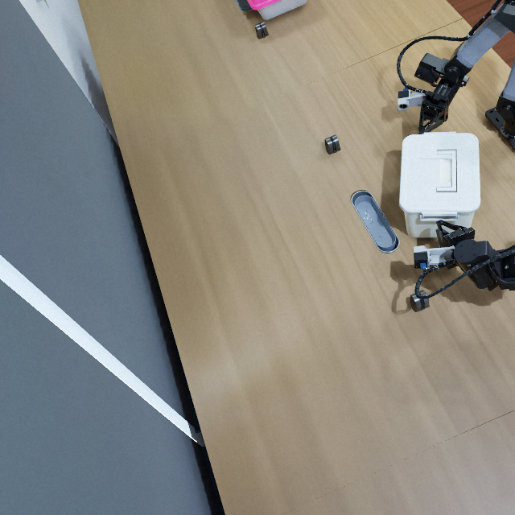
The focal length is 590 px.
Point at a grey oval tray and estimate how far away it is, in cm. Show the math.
Pixel: (366, 212)
Endpoints: (365, 227), (385, 215)
Apparent size = sqrt((385 - 365)^2 + (227 - 215)^2) = 23 px
Actual size ≈ 6.6 cm
Depth = focal length * actual size / apparent size = 590 * 6.6 / 23 = 169.3 cm
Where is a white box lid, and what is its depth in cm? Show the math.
Pixel: (445, 179)
Endpoints: (400, 173), (479, 173)
Apparent size = 479 - 400 = 79 px
Actual size ≈ 19.0 cm
Depth = focal length * actual size / apparent size = 590 * 19.0 / 79 = 141.9 cm
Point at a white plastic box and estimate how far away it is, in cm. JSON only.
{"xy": [413, 222], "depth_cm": 150.0}
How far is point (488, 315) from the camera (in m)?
1.419
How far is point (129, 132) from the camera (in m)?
2.049
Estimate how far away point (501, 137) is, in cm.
167.8
